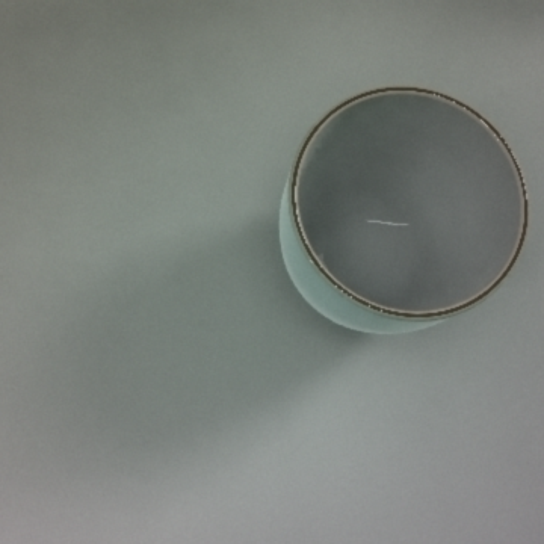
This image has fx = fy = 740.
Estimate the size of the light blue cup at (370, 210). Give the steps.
Actual size ≈ 7.5 cm
Endpoints: (279, 210), (530, 210)
Apparent size = 530 - 279 = 251 px
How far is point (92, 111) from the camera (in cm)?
29.4
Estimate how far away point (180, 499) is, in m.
0.265
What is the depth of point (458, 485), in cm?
27.5
